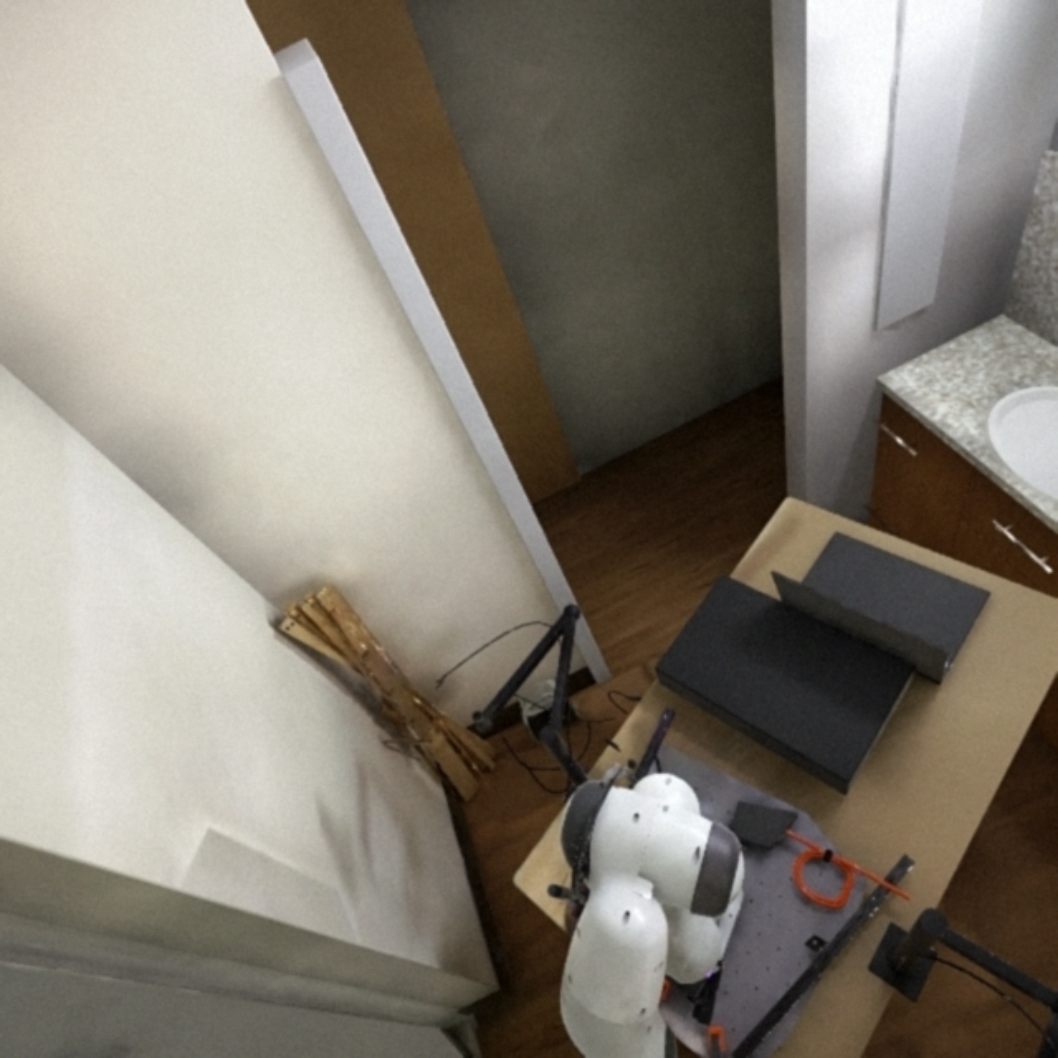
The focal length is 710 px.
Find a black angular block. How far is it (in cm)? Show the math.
Location: (761, 827)
Edges: (755, 846), (768, 806)
Apparent size = √((768 - 755)² + (846 - 806)²) = 42 px
Real size ≈ 8.1 cm
Depth = focal length · real size / apparent size = 710 · 8.1 / 42 = 136.9 cm
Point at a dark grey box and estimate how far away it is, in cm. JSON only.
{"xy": [880, 609], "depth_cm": 165.1}
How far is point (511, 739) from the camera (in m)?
2.595
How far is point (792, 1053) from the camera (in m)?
1.247
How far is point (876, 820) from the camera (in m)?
1.419
